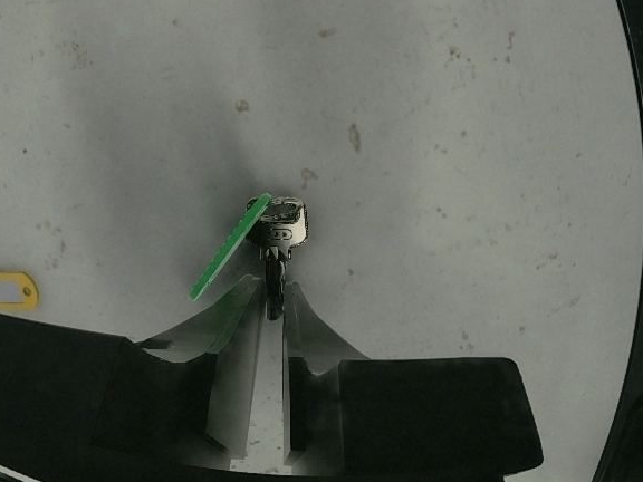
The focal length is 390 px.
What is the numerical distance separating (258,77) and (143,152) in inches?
2.17

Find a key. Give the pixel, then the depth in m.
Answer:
[271,248], 0.145 m

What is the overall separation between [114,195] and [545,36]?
201 millimetres

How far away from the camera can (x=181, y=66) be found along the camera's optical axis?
0.130 metres

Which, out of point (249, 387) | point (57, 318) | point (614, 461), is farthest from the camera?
point (614, 461)

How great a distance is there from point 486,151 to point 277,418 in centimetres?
16.7

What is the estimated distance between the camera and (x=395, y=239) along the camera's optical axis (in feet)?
0.525

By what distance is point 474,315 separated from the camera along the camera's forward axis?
177mm

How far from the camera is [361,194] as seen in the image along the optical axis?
0.501 feet

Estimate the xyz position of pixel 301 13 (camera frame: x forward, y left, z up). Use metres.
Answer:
(0.127, 0.006, 0.085)

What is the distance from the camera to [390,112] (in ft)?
0.467

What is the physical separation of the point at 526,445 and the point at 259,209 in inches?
4.01

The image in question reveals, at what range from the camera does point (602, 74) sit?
140 mm

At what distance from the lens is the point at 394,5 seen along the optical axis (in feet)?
0.420

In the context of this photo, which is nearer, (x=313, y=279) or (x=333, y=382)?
(x=333, y=382)

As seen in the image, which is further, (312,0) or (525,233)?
(525,233)

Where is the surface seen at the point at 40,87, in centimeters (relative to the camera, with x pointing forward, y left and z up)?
(12.6, 12.1, 6.6)

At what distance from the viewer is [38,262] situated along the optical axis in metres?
0.153
